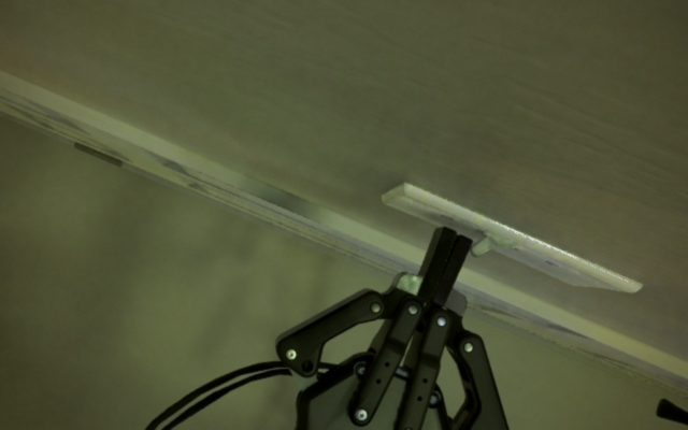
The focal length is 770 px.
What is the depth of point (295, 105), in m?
0.30
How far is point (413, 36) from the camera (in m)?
0.17
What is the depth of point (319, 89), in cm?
25.3
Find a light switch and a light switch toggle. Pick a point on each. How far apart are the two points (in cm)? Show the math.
Light switch: pixel (441, 208), depth ≈ 36.4 cm
Light switch toggle: pixel (491, 243), depth ≈ 40.0 cm
Gap across the image ≈ 3.6 cm
Depth gap = 40.0 - 36.4 = 3.6 cm
Distance = √(gap across the image² + depth gap²) = √(3.6² + 3.6²) = 5.1 cm
